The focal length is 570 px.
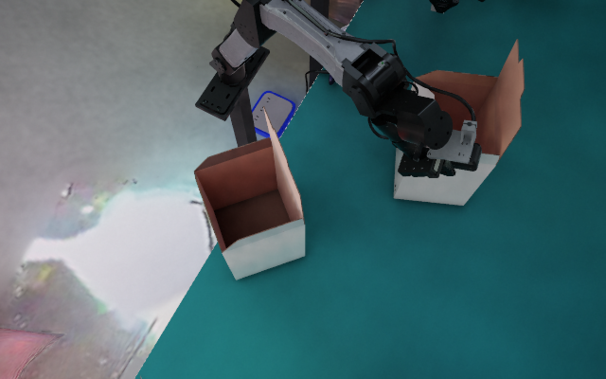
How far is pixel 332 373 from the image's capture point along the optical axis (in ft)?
3.703

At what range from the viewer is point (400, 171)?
3.132 feet

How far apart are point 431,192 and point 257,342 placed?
0.471 m

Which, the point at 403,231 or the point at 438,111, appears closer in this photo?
the point at 438,111

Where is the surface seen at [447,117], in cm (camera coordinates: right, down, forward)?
(20.7, -10.4, 82.4)

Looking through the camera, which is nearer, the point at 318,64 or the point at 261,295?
the point at 261,295

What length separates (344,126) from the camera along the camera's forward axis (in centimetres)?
131.8

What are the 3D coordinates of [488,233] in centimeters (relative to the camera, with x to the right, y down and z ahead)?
(39.6, 9.4, 122.8)

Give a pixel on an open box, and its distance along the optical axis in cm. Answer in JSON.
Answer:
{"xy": [249, 205], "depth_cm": 124.7}

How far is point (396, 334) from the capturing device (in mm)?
1155

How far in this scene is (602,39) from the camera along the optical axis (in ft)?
4.593

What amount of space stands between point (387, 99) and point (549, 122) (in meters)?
0.634

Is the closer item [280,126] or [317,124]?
[317,124]

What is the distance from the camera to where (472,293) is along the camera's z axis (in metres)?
1.184

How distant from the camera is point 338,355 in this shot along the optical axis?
114.1cm

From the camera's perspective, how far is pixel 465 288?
1187 millimetres

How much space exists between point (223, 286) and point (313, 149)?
1.195 ft

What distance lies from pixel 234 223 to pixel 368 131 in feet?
1.217
